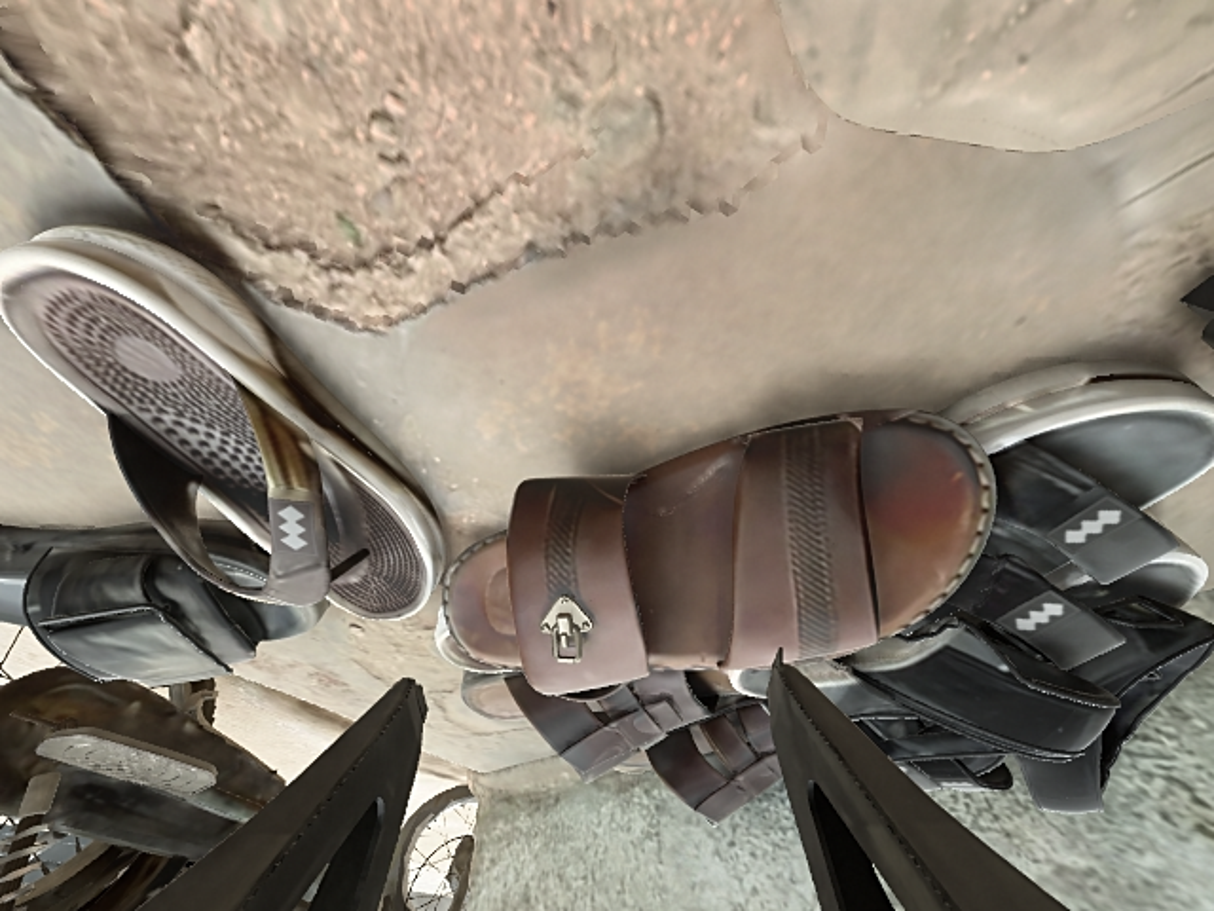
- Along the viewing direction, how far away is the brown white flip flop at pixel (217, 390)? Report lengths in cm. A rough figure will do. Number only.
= 20
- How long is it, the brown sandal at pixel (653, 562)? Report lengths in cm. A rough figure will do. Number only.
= 30
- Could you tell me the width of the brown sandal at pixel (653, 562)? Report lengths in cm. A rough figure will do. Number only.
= 11
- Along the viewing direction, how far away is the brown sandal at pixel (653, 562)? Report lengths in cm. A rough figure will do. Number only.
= 24
